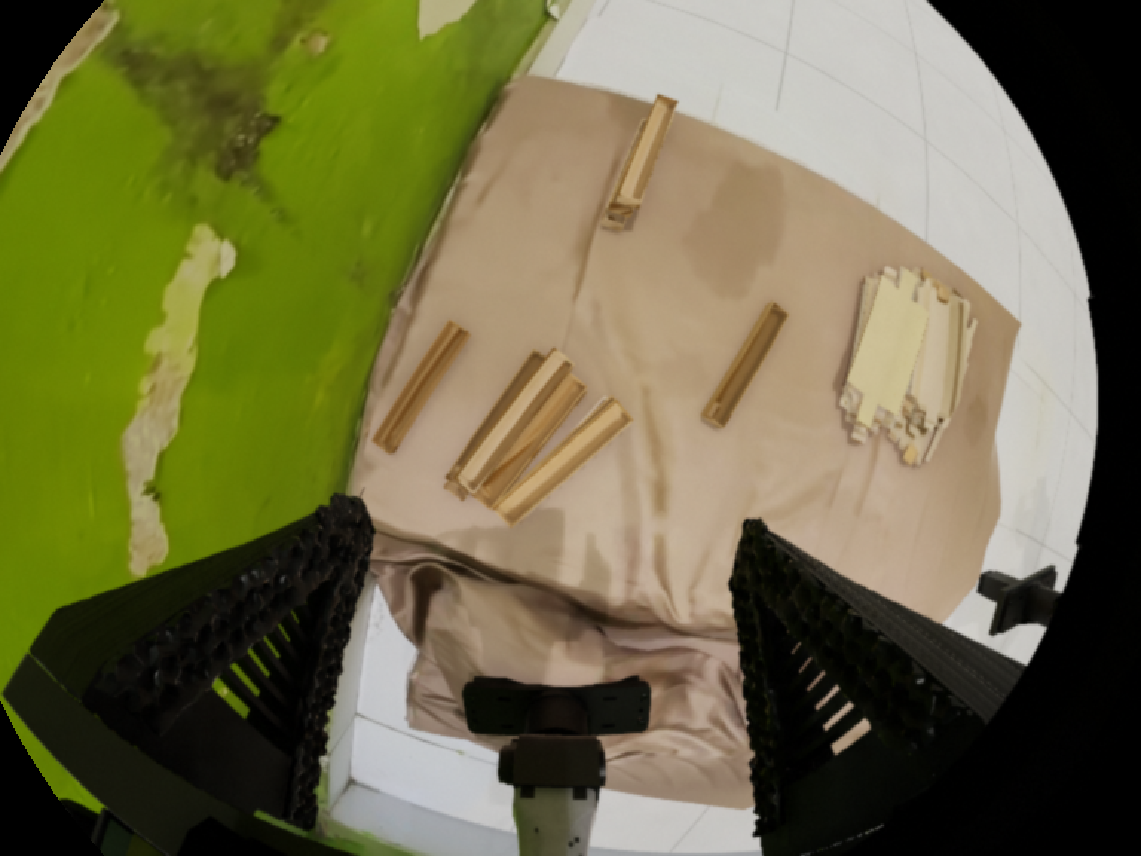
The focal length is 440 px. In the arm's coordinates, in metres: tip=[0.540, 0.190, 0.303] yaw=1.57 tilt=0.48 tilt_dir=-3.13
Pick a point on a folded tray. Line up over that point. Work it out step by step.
Folded tray: at (652, 147)
Where the gripper would land: (560, 445)
Offset right in the image ≈ 0.069 m
Offset up in the image ≈ 0.288 m
Image right, in the arm's axes = (cos(yaw), sin(yaw)) = (cos(1.57), sin(1.57)) = (0.001, 1.000)
Image up, in the arm's axes = (-sin(yaw), cos(yaw)) = (-1.000, 0.001)
Move = offset right * image right + offset up * image up = 0.069 * (0.001, 1.000) + 0.288 * (-1.000, 0.001) = (-0.288, 0.069) m
New position = tip + move = (0.540, 0.190) + (-0.288, 0.069) = (0.252, 0.259) m
Distance to move = sqrt((-0.288)^2 + 0.069^2) = 0.296 m
Lined up before moving (within 0.02 m)? 0.296 >= 0.02, so no
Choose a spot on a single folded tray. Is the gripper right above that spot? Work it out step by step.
Single folded tray: at (401, 407)
Where the gripper would land: (560, 445)
Offset right in the image ≈ -0.153 m
Offset up in the image ≈ 0.023 m
Image right, in the arm's axes = (cos(yaw), sin(yaw)) = (cos(1.57), sin(1.57)) = (0.001, 1.000)
Image up, in the arm's axes = (-sin(yaw), cos(yaw)) = (-1.000, 0.001)
Move = offset right * image right + offset up * image up = -0.153 * (0.001, 1.000) + 0.023 * (-1.000, 0.001) = (-0.023, -0.153) m
New position = tip + move = (0.540, 0.190) + (-0.023, -0.153) = (0.517, 0.037) m
Distance to move = sqrt((-0.023)^2 + (-0.153)^2) = 0.155 m
Lined up (within 0.02 m)? 0.155 >= 0.02, so no
